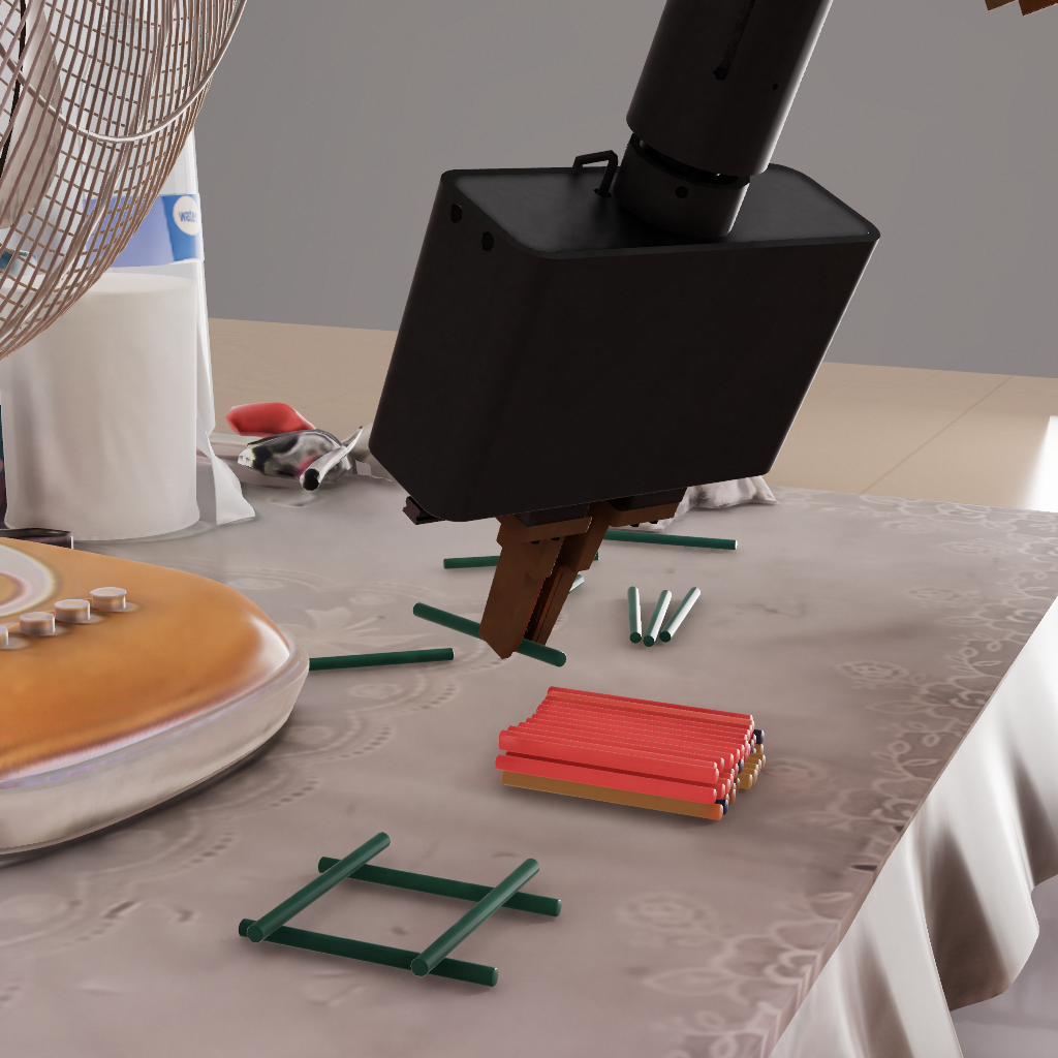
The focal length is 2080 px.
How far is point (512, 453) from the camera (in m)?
0.581
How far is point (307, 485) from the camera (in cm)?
108.0
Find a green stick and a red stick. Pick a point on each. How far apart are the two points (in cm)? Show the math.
Green stick: pixel (437, 655), depth ≈ 81.9 cm
Red stick: pixel (535, 768), depth ≈ 67.7 cm
Offset across the image ≈ 4.7 cm
Depth offset = 81.9 - 67.7 = 14.2 cm
Distance = sqrt(offset across the image^2 + depth offset^2) = sqrt(4.7^2 + 14.2^2) = 15.0 cm
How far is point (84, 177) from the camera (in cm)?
66.3
